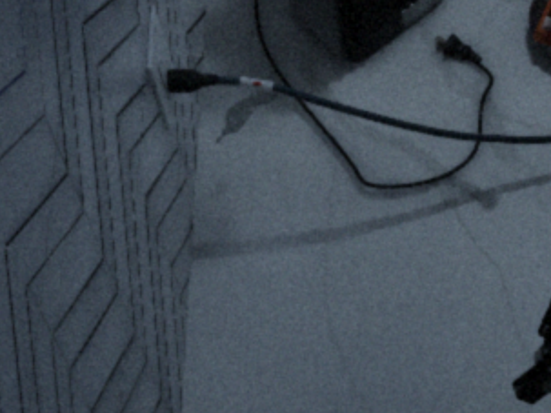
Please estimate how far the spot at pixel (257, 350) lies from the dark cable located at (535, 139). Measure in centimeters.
about 38 centimeters
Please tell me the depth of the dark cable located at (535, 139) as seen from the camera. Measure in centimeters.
about 213 centimeters
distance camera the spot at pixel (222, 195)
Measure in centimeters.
about 221 centimeters
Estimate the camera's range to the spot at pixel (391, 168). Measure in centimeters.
about 220 centimeters
